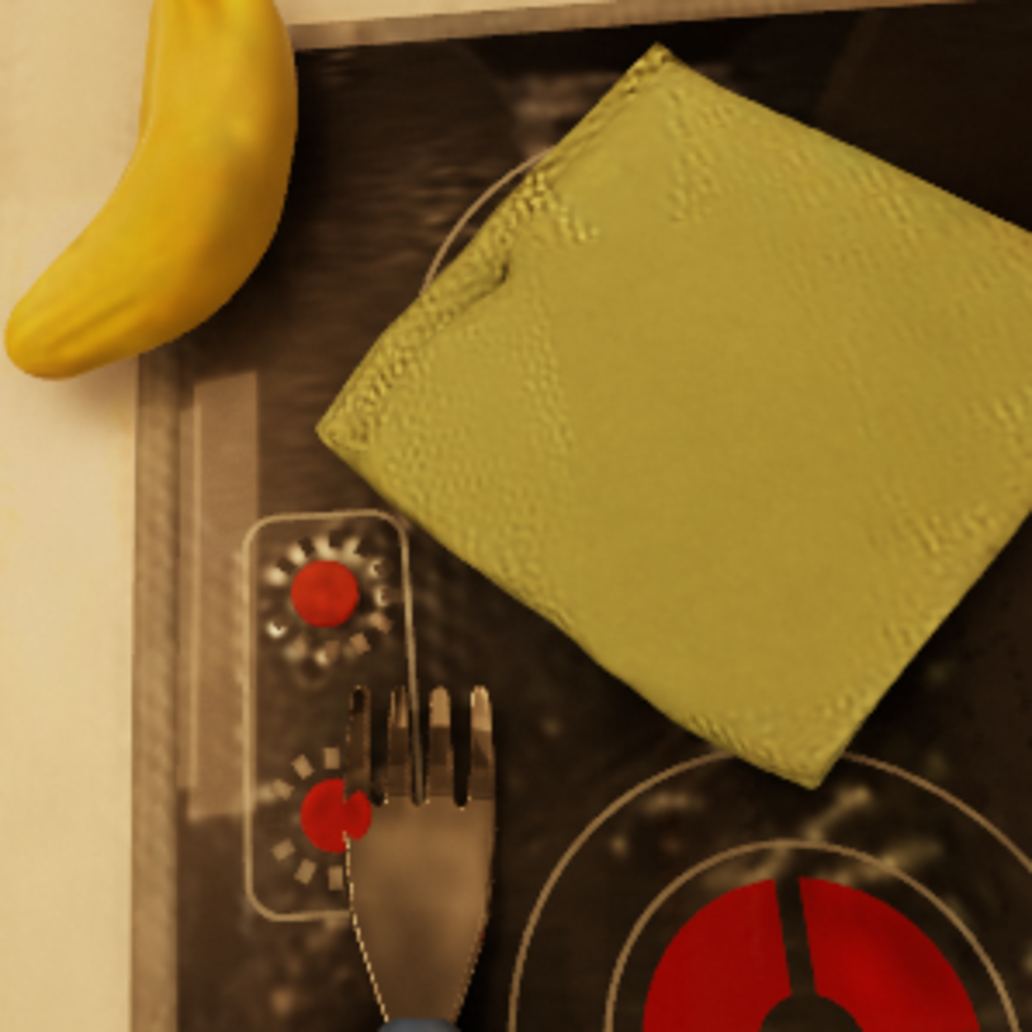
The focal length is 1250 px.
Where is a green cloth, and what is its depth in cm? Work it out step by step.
Pixel: (742, 552)
Edge pixels: (507, 197), (991, 560)
Size in pixels = √((991 - 507)² + (560 - 197)²) = 605 px
Real size ≈ 10.6 cm
Depth = focal length × real size / size in pixels = 1250 × 10.6 / 605 = 21.9 cm
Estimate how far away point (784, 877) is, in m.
0.20
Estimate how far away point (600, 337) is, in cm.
22.1
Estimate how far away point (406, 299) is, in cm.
23.3
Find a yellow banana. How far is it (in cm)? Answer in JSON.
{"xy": [240, 105], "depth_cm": 21.8}
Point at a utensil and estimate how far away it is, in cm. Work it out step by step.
Pixel: (413, 857)
Edge pixels: (350, 915), (488, 915)
Size in pixels = 488 - 350 = 138 px
Real size ≈ 2.1 cm
Depth = focal length × real size / size in pixels = 1250 × 2.1 / 138 = 19.0 cm
